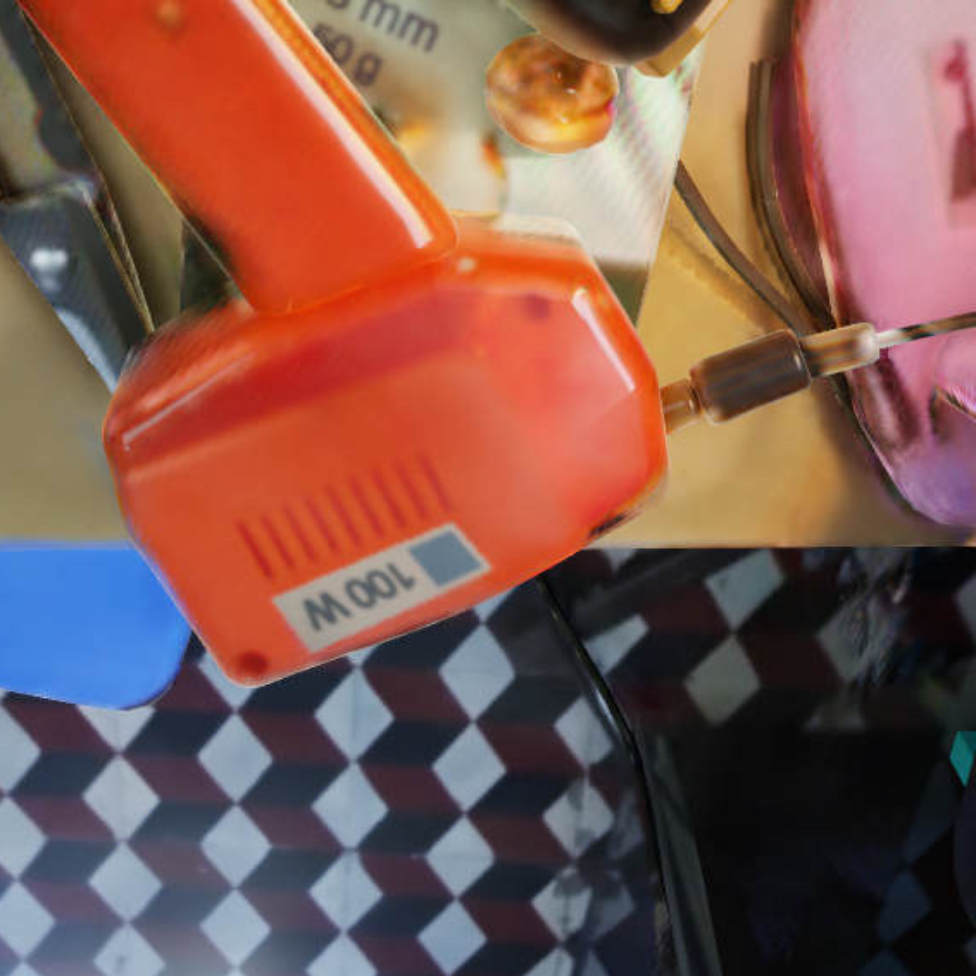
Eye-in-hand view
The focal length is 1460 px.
- Compute the distance from the fingertips to the red-handled scissors seen at 30,112.
- 11.5 inches.
- Compute the distance from the fingertips to the spot at 849,371.
- 12.5 inches.
- Compute the distance from the fingertips to the red-orange soldering gun seen at 368,468.
- 7.2 inches.
- Compute the distance from the fingertips to the spot at 164,406.
- 7.4 inches.
- Compute the distance from the fingertips to the spot at 344,633.
- 7.7 inches.
